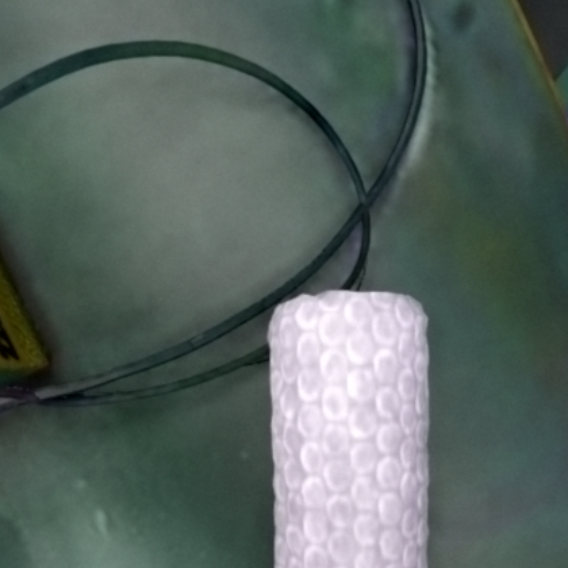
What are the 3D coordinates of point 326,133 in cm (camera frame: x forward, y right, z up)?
(25.0, 2.2, 5.8)

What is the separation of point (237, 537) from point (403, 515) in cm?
10.4

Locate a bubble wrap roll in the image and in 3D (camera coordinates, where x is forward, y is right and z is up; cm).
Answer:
[340,505], at (16.4, 2.1, -8.4)

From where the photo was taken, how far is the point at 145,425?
24.5 centimetres

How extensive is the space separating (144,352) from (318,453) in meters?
0.118

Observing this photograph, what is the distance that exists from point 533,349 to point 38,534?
0.269 meters

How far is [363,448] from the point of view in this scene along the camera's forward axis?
16.7 cm

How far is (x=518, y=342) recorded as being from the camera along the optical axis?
0.235 m

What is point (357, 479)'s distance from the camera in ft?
0.541

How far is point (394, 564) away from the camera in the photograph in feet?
0.524

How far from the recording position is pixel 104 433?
0.807 feet

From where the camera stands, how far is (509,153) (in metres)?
0.253

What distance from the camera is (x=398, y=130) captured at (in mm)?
260

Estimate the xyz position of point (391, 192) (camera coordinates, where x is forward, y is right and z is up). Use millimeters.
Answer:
(255, 54, 35)
